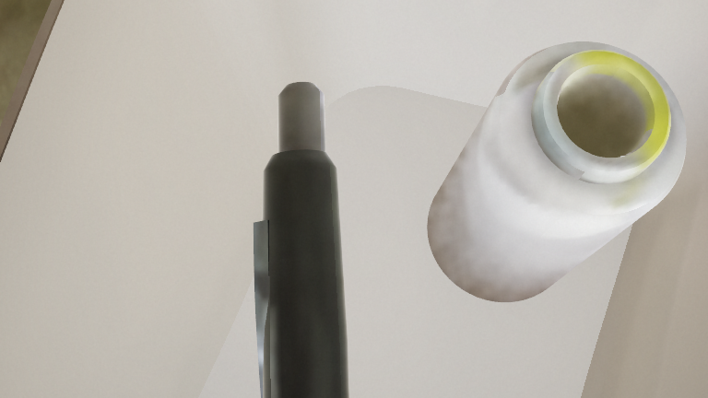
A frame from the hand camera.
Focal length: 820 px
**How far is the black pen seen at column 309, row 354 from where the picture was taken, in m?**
0.111 meters

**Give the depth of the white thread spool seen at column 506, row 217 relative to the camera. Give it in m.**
0.177 meters

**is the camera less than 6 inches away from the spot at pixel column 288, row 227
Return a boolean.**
True

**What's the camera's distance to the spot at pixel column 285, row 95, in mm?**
121 millimeters

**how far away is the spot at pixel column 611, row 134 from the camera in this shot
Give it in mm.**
179 millimeters

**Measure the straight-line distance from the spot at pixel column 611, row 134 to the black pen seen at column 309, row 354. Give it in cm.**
9.9 centimeters

